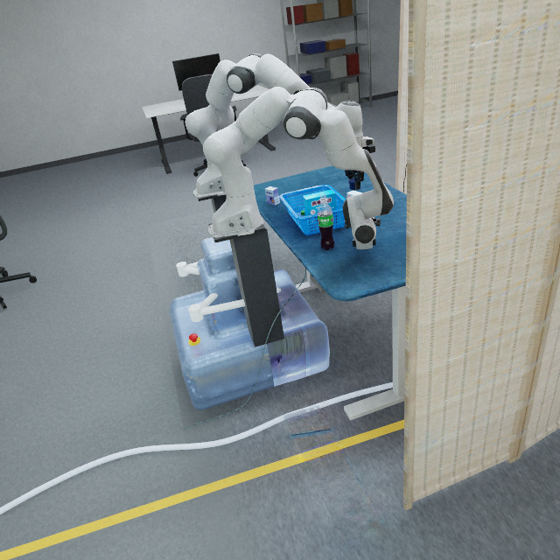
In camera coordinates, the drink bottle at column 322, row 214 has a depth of 1.86 m.
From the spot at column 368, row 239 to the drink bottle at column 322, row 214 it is 0.28 m.
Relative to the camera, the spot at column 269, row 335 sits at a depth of 2.07 m.
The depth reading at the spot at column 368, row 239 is 1.65 m.
